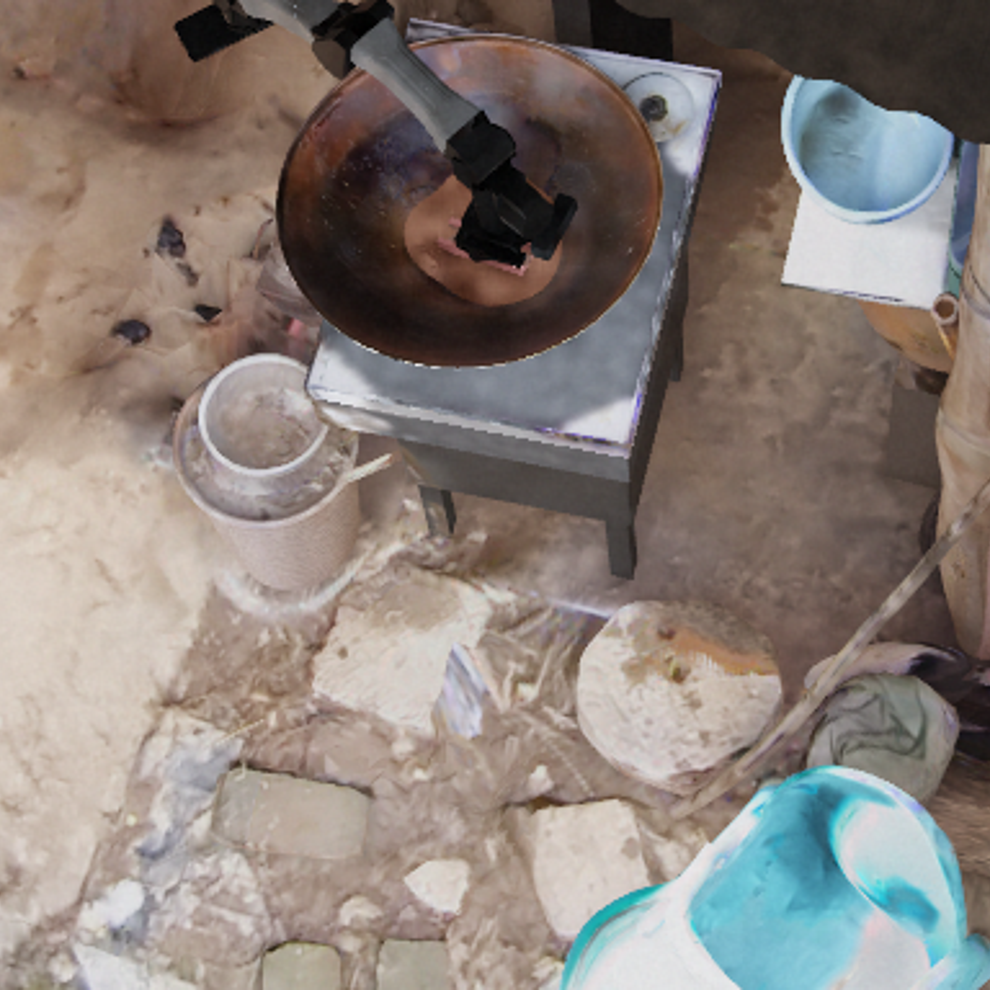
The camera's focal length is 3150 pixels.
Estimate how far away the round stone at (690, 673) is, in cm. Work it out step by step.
True size ~ 29.7 cm
Edges: (607, 757), (743, 621)
Size in pixels = sqrt((743 - 607)**2 + (757 - 621)**2) = 192 px
Distance = focal length * true size / size in pixels = 3150 * 29.7 / 192 = 487.3 cm
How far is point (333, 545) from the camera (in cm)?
482.0
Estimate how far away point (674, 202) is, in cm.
432.2
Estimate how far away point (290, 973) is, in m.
4.669
